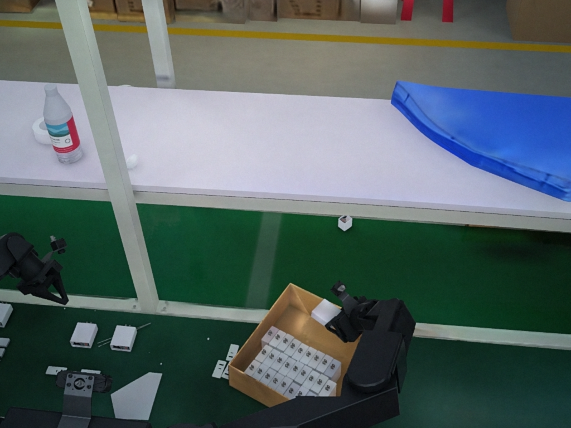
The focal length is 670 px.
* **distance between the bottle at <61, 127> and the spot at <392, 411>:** 1.0 m
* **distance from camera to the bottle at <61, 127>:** 1.6 m
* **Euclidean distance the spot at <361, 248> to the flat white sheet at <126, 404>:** 0.8 m
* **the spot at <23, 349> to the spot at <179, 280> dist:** 0.5 m
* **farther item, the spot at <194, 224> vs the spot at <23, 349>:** the spot at <194, 224>
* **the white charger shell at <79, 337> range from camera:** 1.8 m
